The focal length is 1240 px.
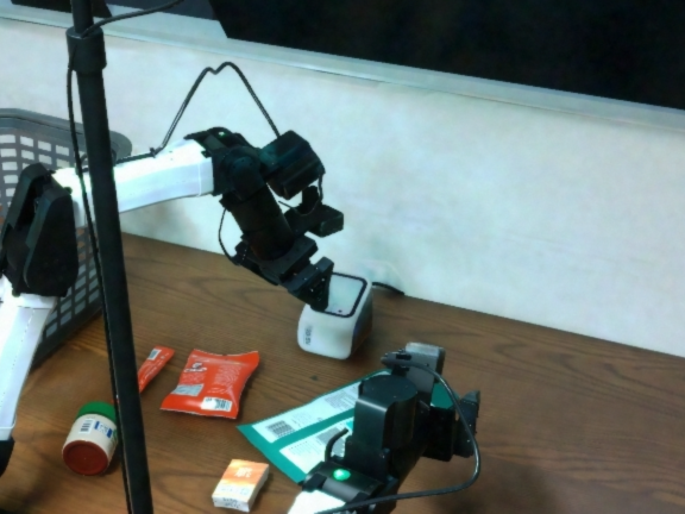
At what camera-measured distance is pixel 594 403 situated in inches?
72.15

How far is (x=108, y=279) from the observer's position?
1.226m

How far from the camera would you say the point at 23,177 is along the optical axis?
4.630 ft

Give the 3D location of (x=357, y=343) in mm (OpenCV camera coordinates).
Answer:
(23, 134, 1924)

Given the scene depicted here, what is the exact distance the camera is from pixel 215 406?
1.780 meters

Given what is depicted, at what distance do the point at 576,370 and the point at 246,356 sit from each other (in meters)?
0.506

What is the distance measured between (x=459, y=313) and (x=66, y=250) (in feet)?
2.716

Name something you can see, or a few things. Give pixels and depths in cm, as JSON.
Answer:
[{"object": "red stick sachet", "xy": [155, 357], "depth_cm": 189.8}, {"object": "green-lidded jar", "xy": [93, 442], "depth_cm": 163.7}, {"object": "red bag", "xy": [206, 392], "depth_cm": 179.6}]

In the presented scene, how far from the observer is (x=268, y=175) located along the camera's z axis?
1.536 meters

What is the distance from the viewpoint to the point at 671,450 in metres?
1.742

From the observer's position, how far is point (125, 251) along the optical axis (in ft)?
7.198

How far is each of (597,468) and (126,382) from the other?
28.59 inches

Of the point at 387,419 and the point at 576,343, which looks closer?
the point at 387,419

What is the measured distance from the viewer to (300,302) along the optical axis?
6.755ft

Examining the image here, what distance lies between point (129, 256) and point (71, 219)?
2.652ft

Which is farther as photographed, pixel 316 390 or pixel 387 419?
pixel 316 390

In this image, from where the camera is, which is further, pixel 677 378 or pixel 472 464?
pixel 677 378

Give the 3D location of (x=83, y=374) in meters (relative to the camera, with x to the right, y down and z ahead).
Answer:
(-0.390, 0.177, 1.872)
